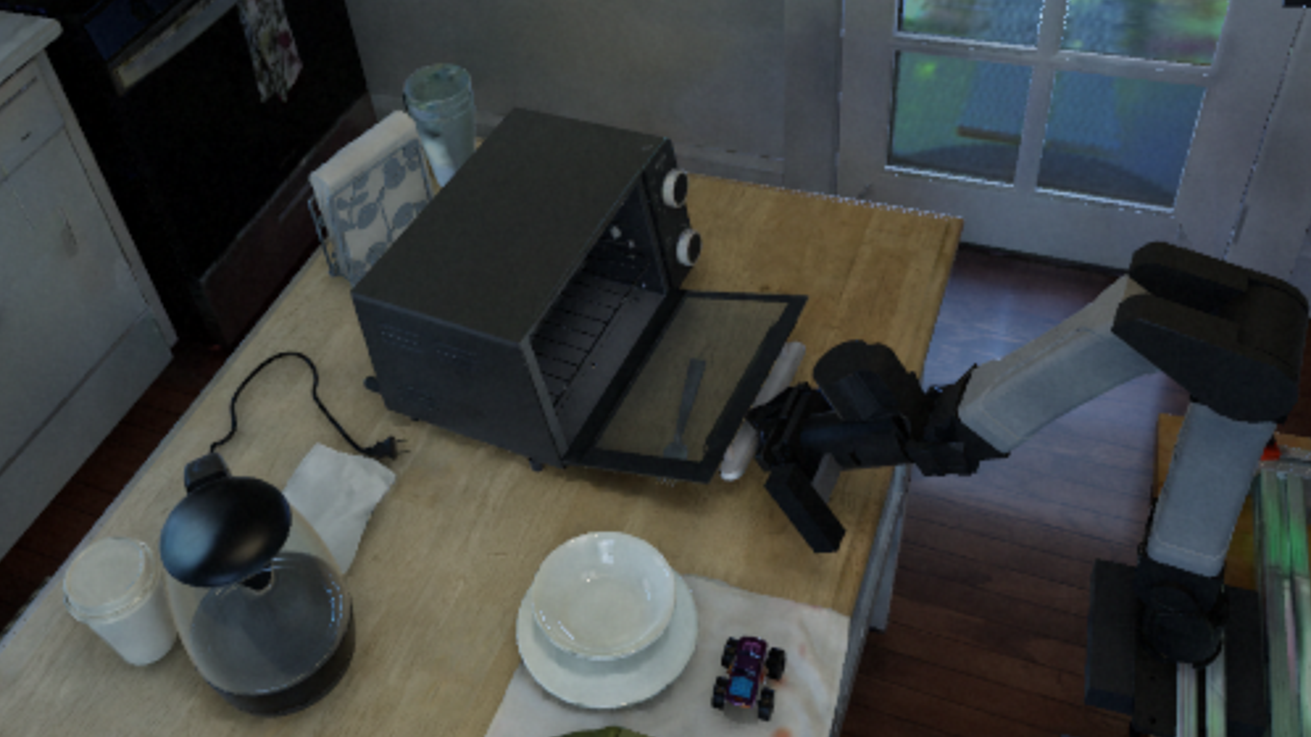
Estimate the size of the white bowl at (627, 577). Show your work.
Actual size ~ 13.6 cm
Opposite edges: (531, 594), (676, 594)
Size in the image = 676 - 531 = 145 px
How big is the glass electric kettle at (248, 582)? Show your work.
Actual size ~ 24.5 cm
Opposite edges: (189, 463), (307, 699)
Size in the image = sqrt((307 - 189)**2 + (699 - 463)**2) = 264 px
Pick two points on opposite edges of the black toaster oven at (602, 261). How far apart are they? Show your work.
Actual size ~ 39.3 cm
Opposite edges: (523, 455), (655, 134)
Size in the image = sqrt((655 - 523)**2 + (455 - 134)**2) = 347 px
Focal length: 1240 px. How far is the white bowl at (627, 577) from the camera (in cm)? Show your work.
Depth = focal length * actual size / size in the image = 1240 * 13.6 / 145 = 116.3 cm
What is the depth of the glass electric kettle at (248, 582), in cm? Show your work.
Depth = focal length * actual size / size in the image = 1240 * 24.5 / 264 = 115.1 cm
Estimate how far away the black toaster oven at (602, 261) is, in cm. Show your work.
Depth = focal length * actual size / size in the image = 1240 * 39.3 / 347 = 140.4 cm
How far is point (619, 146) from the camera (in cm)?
141.4
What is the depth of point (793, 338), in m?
1.44
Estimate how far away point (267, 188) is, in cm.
285.1
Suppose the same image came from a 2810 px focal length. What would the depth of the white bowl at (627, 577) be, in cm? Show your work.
Depth = focal length * actual size / size in the image = 2810 * 13.6 / 145 = 263.6 cm
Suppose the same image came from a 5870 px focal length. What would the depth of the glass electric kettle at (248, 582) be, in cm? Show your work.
Depth = focal length * actual size / size in the image = 5870 * 24.5 / 264 = 544.8 cm
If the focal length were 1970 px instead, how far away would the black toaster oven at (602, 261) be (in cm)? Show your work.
Depth = focal length * actual size / size in the image = 1970 * 39.3 / 347 = 223.1 cm
